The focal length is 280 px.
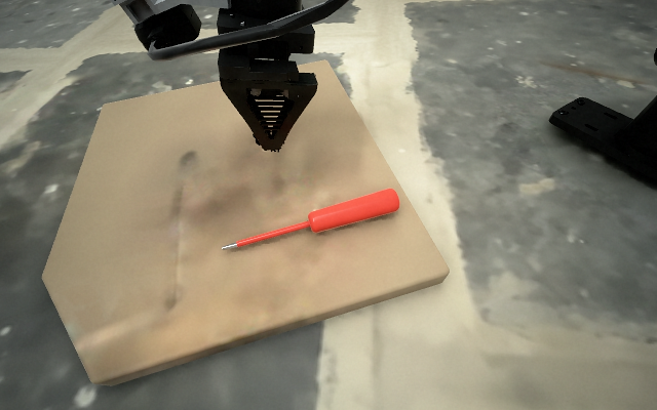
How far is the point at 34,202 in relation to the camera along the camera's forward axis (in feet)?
1.175

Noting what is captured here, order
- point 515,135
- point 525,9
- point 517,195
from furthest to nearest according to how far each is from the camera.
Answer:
point 525,9 > point 515,135 > point 517,195

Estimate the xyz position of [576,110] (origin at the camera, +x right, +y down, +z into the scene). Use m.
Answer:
(0.324, -0.124, 0.367)

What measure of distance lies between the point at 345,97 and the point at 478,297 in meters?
0.310

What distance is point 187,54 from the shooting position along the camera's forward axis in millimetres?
153

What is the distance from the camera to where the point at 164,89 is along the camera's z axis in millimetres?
503

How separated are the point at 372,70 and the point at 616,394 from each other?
50.0 cm

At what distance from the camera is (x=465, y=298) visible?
25.6 cm

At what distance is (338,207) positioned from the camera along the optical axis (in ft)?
0.880

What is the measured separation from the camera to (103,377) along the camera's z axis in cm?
21.3

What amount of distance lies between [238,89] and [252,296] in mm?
167

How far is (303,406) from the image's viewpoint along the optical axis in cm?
21.5

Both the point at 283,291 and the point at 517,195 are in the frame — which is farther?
the point at 517,195

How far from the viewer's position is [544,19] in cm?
57.9

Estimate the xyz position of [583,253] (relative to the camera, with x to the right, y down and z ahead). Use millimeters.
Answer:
(250, 48, 275)

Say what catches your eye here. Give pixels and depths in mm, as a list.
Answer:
- red screwdriver (391, 201): 269 mm

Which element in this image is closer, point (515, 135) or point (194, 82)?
point (515, 135)

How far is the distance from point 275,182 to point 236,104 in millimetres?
126
